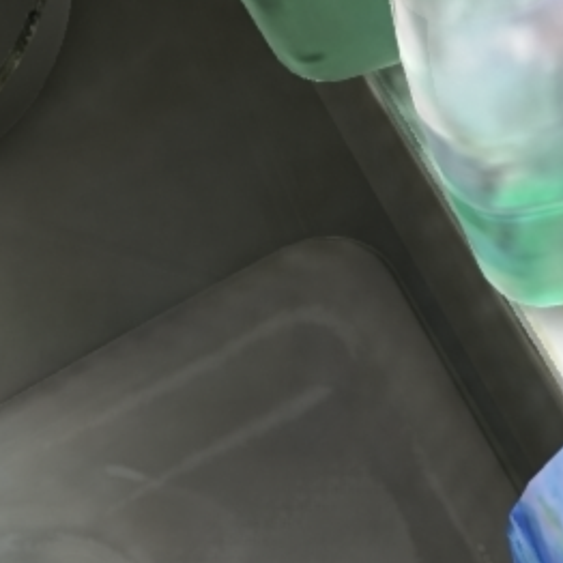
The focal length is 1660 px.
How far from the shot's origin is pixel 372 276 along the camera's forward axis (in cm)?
66.8

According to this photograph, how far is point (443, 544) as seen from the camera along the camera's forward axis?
612 mm

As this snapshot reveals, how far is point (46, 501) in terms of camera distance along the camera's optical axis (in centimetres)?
66.9

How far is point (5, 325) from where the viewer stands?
724 millimetres

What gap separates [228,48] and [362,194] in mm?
103

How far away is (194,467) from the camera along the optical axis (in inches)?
25.98

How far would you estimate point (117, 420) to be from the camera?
670 mm

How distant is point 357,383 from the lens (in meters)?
0.65

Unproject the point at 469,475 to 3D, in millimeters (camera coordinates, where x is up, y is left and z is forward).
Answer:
(-73, -71, 619)

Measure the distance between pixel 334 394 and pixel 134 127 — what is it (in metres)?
0.17

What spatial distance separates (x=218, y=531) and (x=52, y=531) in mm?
71

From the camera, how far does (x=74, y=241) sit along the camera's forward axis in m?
0.73

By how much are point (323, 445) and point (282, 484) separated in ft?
0.07

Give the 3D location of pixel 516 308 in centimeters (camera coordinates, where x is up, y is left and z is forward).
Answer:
(-0.6, -5.3, 36.9)

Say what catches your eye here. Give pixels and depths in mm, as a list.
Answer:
- clear green bottle [544,35]: 285 mm
